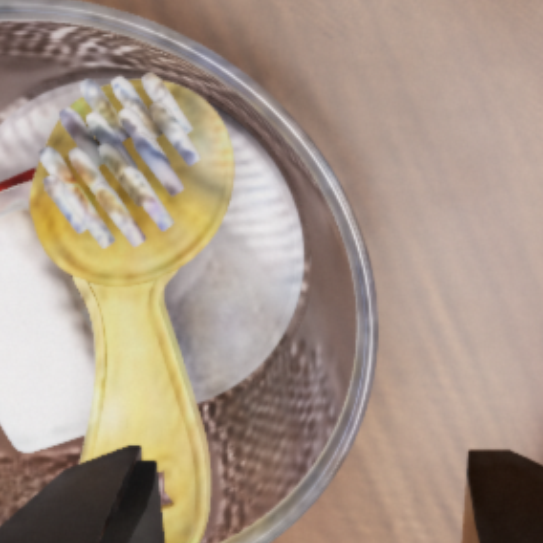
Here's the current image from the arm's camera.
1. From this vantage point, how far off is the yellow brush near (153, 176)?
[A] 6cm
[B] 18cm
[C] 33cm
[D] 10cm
[B]
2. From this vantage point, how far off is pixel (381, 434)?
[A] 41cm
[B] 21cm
[B]
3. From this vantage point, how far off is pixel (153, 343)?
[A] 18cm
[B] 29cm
[A]
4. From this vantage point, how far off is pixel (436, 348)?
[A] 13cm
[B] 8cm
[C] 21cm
[C]
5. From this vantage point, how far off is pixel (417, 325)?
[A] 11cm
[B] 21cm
[B]
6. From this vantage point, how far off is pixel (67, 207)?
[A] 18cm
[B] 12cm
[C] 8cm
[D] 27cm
[A]
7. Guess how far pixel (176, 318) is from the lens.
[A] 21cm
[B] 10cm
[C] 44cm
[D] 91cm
[A]
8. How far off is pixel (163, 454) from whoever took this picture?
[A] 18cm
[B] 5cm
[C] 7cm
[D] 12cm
[A]
